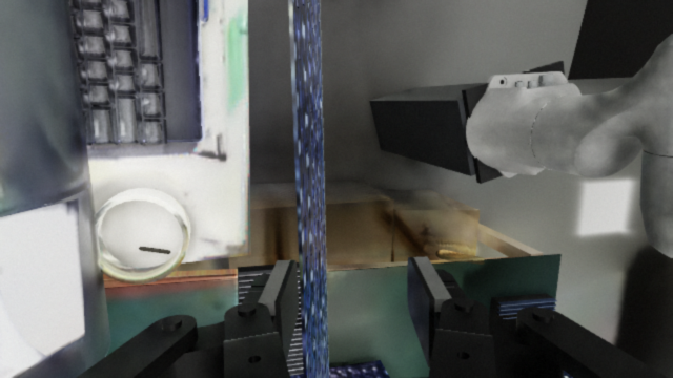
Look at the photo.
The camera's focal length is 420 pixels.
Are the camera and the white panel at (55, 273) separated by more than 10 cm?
Yes

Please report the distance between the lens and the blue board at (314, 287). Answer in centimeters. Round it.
It's about 23 cm away.

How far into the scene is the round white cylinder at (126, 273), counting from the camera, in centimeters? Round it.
Close to 37 cm.

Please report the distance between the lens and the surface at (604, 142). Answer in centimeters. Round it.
50 cm from the camera.

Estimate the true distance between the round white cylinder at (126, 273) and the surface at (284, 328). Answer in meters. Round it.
Around 0.30 m.

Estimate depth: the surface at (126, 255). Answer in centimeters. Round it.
39 cm.

